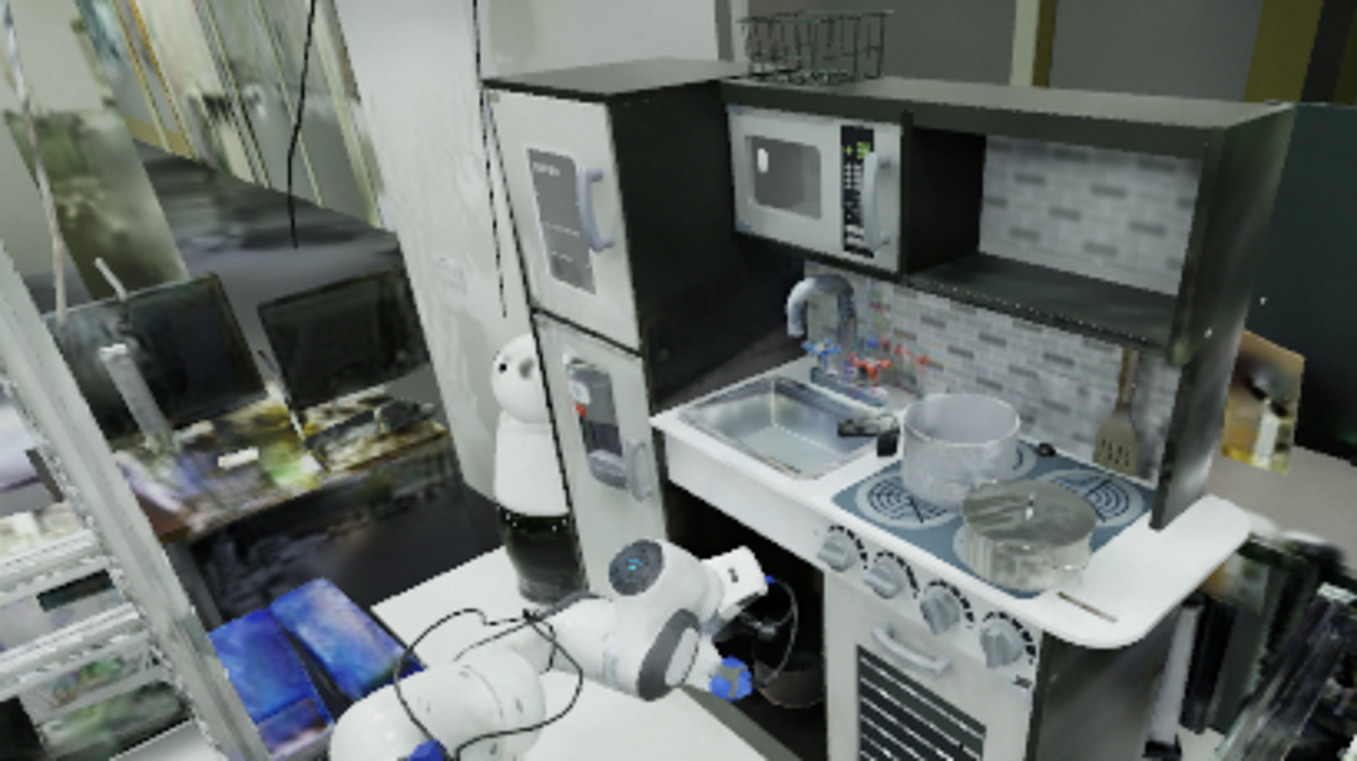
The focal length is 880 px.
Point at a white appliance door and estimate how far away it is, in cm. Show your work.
Pixel: (577, 140)
Edge pixels: (546, 96), (593, 330)
Size in the image = √((593 − 546)² + (330 − 96)²) = 239 px
Real size ≈ 28.4 cm
Distance = focal length × real size ÷ size in the image = 880 × 28.4 ÷ 239 = 104.6 cm
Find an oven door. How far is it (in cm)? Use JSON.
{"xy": [905, 679], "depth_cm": 98.6}
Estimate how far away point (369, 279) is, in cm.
242.6
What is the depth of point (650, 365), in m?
1.100
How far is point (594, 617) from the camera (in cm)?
101.2
